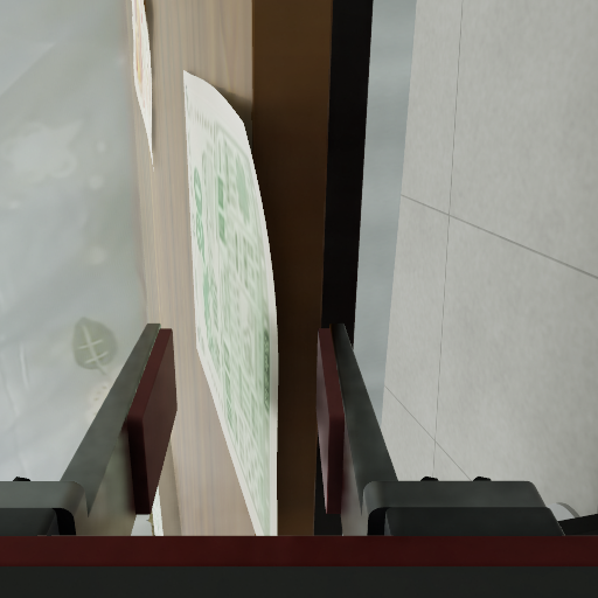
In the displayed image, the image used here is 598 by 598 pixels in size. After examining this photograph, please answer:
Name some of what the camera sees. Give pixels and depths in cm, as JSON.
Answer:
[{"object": "green printed paper", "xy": [234, 345], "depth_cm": 21.5}, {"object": "torn printed paper", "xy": [145, 64], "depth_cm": 48.0}]

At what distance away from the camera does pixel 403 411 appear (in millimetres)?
2028

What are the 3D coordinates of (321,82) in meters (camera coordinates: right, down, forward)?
(0.006, -0.054, 0.172)

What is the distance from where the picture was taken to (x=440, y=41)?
5.264 feet

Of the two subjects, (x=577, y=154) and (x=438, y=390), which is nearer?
(x=577, y=154)

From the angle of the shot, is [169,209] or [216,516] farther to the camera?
[169,209]

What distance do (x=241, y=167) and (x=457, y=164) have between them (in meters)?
1.49

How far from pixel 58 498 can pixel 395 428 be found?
2.06 meters

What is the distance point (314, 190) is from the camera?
0.600ft

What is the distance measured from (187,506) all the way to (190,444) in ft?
0.32

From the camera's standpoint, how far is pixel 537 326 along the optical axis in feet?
4.42

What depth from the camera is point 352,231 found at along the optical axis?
0.808ft

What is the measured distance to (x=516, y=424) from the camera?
4.763ft

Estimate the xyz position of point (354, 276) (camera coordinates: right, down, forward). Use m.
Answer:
(0.020, -0.008, 0.254)

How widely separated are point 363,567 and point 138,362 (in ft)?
0.27

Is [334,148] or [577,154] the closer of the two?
[334,148]

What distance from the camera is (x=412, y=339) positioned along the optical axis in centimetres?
191.5

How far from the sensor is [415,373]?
75.66 inches
